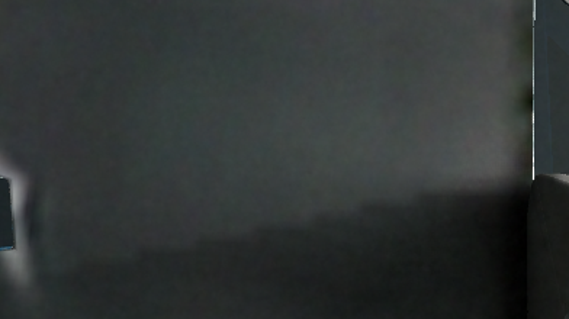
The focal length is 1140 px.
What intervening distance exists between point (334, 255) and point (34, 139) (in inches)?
1.20

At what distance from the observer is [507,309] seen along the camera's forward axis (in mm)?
108

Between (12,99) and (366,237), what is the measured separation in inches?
1.41

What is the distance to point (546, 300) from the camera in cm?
10.1

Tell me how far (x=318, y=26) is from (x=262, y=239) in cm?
2.1

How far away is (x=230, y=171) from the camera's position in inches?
4.23

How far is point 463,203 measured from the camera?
10.8 centimetres

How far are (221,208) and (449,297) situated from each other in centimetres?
2.3

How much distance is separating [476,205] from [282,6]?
26mm

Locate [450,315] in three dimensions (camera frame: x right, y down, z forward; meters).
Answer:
(0.016, 0.015, 0.108)

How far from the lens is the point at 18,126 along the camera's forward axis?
10.7 centimetres

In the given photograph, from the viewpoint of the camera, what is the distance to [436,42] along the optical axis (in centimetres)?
10.8

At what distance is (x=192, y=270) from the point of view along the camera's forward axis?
10.7 cm

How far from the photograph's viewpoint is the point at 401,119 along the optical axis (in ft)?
0.353

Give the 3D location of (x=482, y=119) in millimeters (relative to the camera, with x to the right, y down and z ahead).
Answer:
(19, -4, 108)

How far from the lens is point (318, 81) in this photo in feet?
0.353

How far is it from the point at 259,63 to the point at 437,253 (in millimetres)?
25

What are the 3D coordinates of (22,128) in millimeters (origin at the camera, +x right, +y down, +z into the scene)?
(-25, -3, 107)
